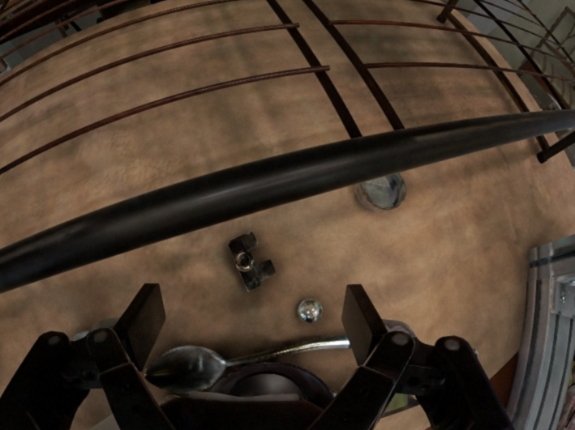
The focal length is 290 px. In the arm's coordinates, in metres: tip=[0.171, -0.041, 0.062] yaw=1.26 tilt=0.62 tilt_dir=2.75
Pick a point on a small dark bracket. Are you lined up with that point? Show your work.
Small dark bracket: pixel (238, 253)
Spot straight below the gripper: (251, 294)
Error right in the image ≈ -0.009 m
Error up in the image ≈ 0.028 m
Image right, in the arm's axes = (cos(yaw), sin(yaw)) = (cos(1.26), sin(1.26)) = (0.306, 0.952)
Image up, in the arm's axes = (-sin(yaw), cos(yaw)) = (-0.952, 0.306)
Move = error right · image right + error up · image up = -0.009 · (0.306, 0.952) + 0.028 · (-0.952, 0.306) = (-0.029, 0.000) m
Goal = tip + move = (0.171, -0.041) + (-0.029, 0.000) = (0.142, -0.041) m
Length of the move = √((-0.029)² + 0.000²) = 0.029 m
Lined up (within 0.02 m)? 0.029 ≥ 0.02, so no
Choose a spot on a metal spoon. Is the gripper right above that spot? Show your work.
Metal spoon: pixel (172, 377)
Spot straight below the gripper: (251, 294)
Error right in the image ≈ -0.059 m
Error up in the image ≈ -0.065 m
Image right, in the arm's axes = (cos(yaw), sin(yaw)) = (cos(1.26), sin(1.26)) = (0.306, 0.952)
Image up, in the arm's axes = (-sin(yaw), cos(yaw)) = (-0.952, 0.306)
Move = error right · image right + error up · image up = -0.059 · (0.306, 0.952) + (-0.065) · (-0.952, 0.306) = (0.044, -0.076) m
Goal = tip + move = (0.171, -0.041) + (0.044, -0.076) = (0.215, -0.117) m
Length of the move = √(0.044² + (-0.076)²) = 0.088 m
Lined up (within 0.02 m)? 0.088 ≥ 0.02, so no
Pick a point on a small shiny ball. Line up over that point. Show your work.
Small shiny ball: pixel (311, 312)
Spot straight below the gripper: (251, 294)
Error right in the image ≈ 0.043 m
Error up in the image ≈ -0.015 m
Image right, in the arm's axes = (cos(yaw), sin(yaw)) = (cos(1.26), sin(1.26)) = (0.306, 0.952)
Image up, in the arm's axes = (-sin(yaw), cos(yaw)) = (-0.952, 0.306)
Move = error right · image right + error up · image up = 0.043 · (0.306, 0.952) + (-0.015) · (-0.952, 0.306) = (0.027, 0.036) m
Goal = tip + move = (0.171, -0.041) + (0.027, 0.036) = (0.198, -0.005) m
Length of the move = √(0.027² + 0.036²) = 0.045 m
Lined up before moving (within 0.02 m)? 0.045 ≥ 0.02, so no
